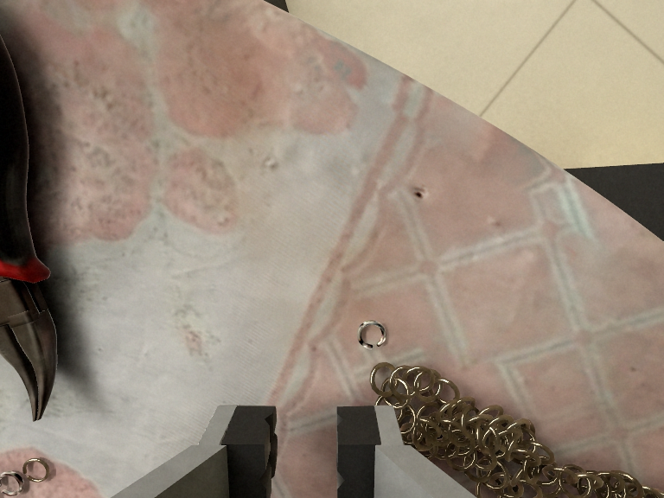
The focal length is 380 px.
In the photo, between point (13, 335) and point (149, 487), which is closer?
point (149, 487)

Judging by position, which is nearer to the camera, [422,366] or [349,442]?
[349,442]

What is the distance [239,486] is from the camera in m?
0.084

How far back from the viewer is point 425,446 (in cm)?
11.6

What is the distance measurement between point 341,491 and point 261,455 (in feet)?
0.064

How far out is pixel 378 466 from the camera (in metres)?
0.082

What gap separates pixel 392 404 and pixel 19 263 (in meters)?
0.114

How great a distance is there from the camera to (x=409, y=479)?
2.86 inches

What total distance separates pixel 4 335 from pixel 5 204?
38 mm

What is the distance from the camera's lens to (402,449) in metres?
0.081

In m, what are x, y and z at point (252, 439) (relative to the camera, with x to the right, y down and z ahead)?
(-0.018, 0.042, 0.084)

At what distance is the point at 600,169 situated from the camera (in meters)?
0.539

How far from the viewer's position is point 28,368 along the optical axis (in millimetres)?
112

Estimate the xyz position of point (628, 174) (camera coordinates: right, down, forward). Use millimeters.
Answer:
(376, -95, 486)

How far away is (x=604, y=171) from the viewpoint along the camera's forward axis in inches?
20.88

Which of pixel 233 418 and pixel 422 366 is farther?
pixel 422 366
